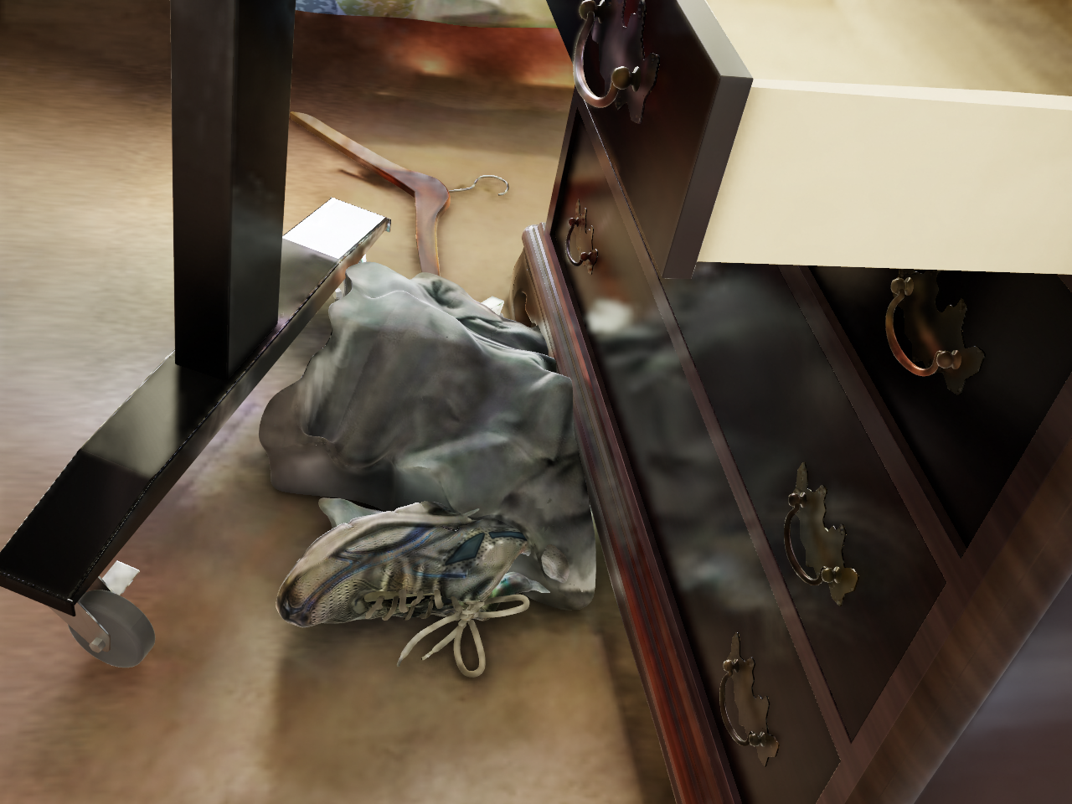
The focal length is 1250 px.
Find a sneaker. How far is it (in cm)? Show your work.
Pixel: (356, 579)
Opposite edges: (316, 539), (508, 615)
Size in pixels = √((508 − 316)² + (615 − 539)²) = 206 px
Actual size ≈ 18.8 cm
Depth = focal length × actual size ÷ size in pixels = 1250 × 18.8 ÷ 206 = 114.1 cm
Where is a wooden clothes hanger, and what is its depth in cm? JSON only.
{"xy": [428, 211], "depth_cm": 163.9}
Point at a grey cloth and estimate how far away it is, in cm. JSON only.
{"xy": [502, 410], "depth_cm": 118.1}
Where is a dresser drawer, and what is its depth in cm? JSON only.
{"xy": [806, 445], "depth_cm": 79.9}
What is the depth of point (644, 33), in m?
0.494
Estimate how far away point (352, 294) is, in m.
1.229
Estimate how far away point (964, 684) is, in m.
0.644
